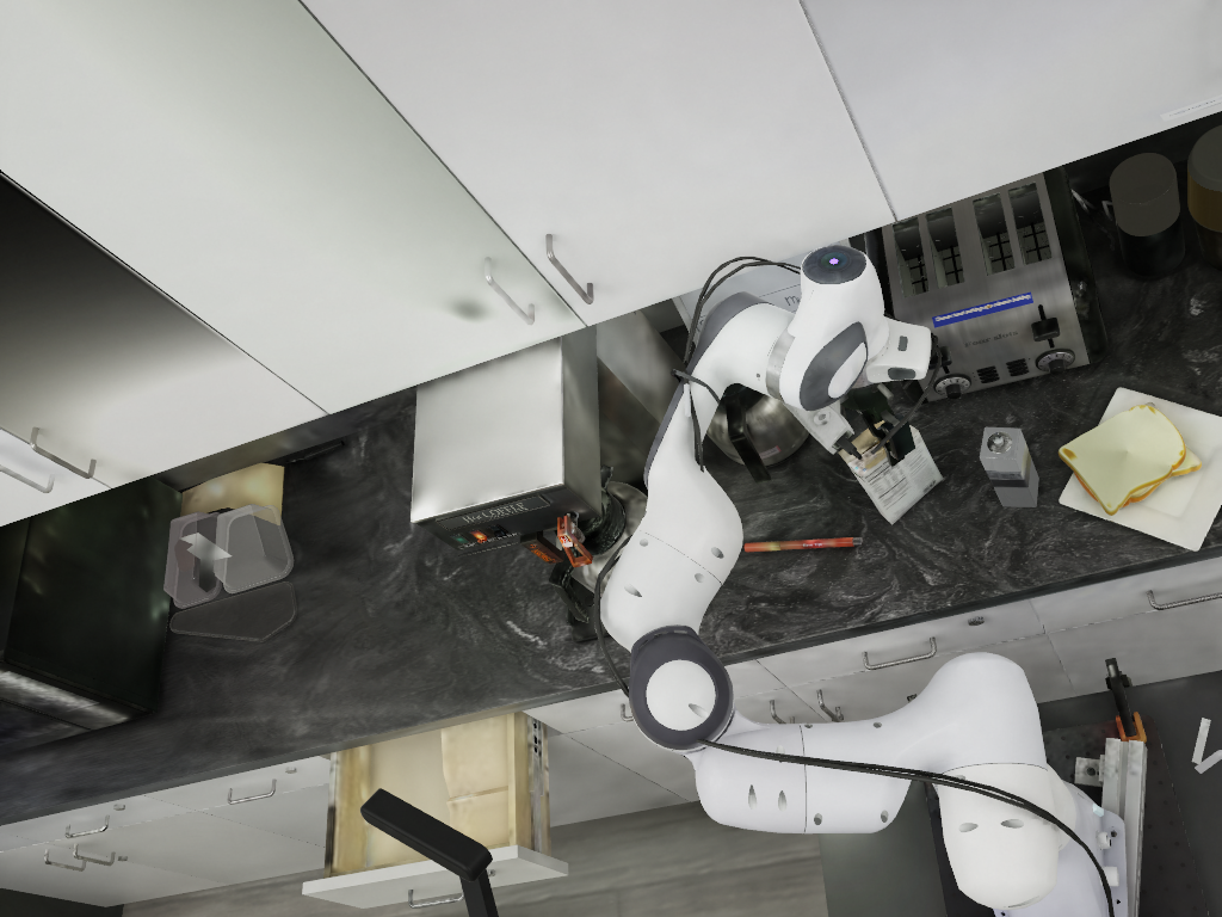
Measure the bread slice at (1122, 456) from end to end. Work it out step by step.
Actual span ≈ 13.3 cm
Edge pixels: (1084, 483), (1172, 422)
Apparent span = sqrt((1172 - 1084)^2 + (483 - 422)^2) = 107 px
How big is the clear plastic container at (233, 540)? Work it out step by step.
Actual span ≈ 24.4 cm
Edge pixels: (165, 567), (286, 531)
Apparent span = sqrt((286 - 165)^2 + (567 - 531)^2) = 126 px
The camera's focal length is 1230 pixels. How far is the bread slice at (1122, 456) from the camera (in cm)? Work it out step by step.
Distance = focal length * actual span / apparent span = 1230 * 13.3 / 107 = 152.9 cm
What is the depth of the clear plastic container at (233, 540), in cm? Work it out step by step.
Distance = focal length * actual span / apparent span = 1230 * 24.4 / 126 = 238.2 cm
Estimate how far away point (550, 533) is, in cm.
200.0
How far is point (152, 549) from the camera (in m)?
2.31
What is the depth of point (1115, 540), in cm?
159.1
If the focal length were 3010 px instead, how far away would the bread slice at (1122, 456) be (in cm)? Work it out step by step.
Distance = focal length * actual span / apparent span = 3010 * 13.3 / 107 = 374.1 cm
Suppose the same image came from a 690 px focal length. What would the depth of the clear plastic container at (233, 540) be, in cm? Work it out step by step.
Distance = focal length * actual span / apparent span = 690 * 24.4 / 126 = 133.6 cm
